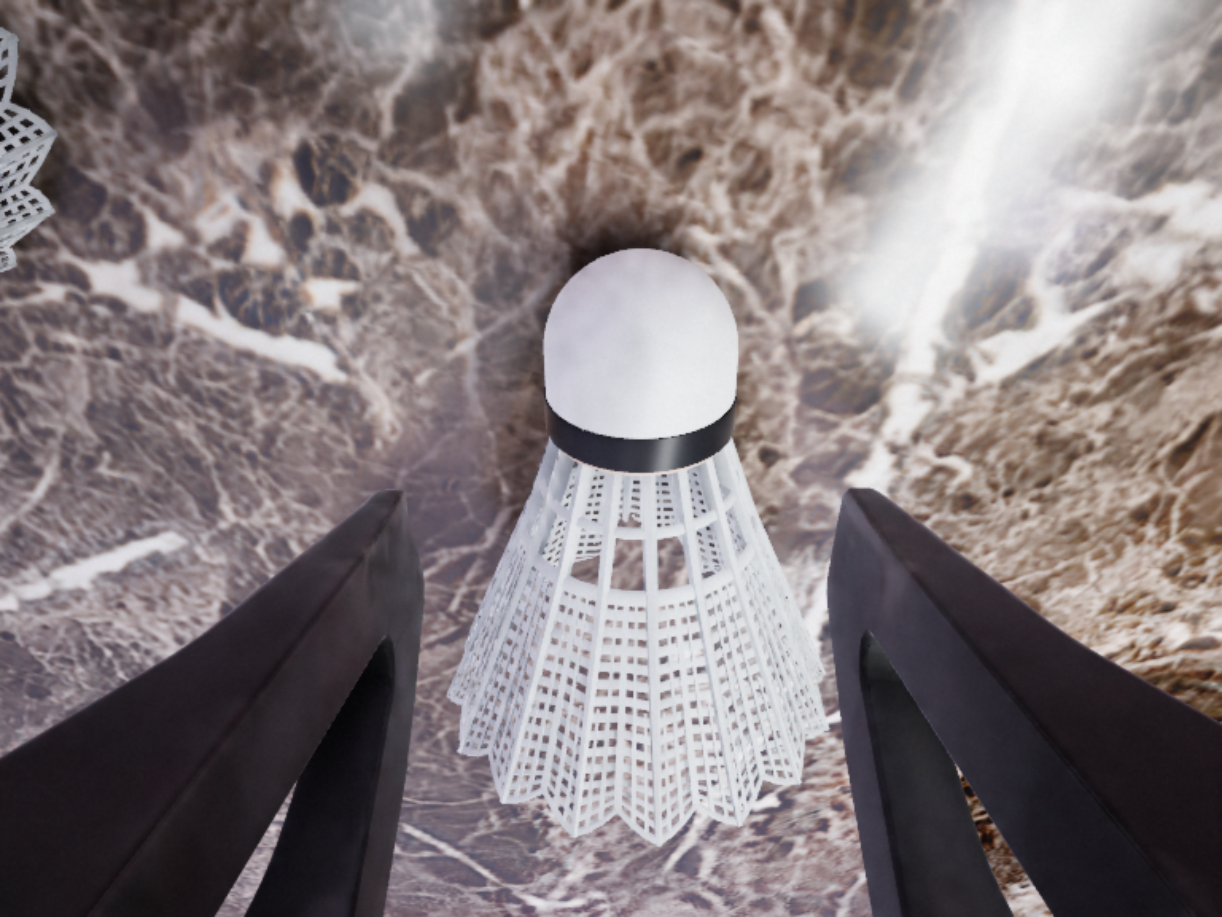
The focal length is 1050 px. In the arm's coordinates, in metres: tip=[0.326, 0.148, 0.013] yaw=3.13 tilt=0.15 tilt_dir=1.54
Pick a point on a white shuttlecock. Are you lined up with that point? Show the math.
White shuttlecock: pixel (640, 362)
Spot straight below the gripper: (622, 329)
Offset right in the image ~ 0.002 m
Offset up in the image ~ -0.003 m
Image right, in the arm's axes = (cos(yaw), sin(yaw)) = (cos(3.13), sin(3.13)) = (-1.000, 0.012)
Image up, in the arm's axes = (-sin(yaw), cos(yaw)) = (-0.012, -1.000)
Move = offset right * image right + offset up * image up = 0.002 * (-1.000, 0.012) + (-0.003) * (-0.012, -1.000) = (-0.002, 0.003) m
New position = tip + move = (0.326, 0.148) + (-0.002, 0.003) = (0.324, 0.151) m
Distance to move = sqrt((-0.002)**2 + 0.003**2) = 0.004 m
Lined up (within 0.02 m)? 0.004 < 0.02, so yes
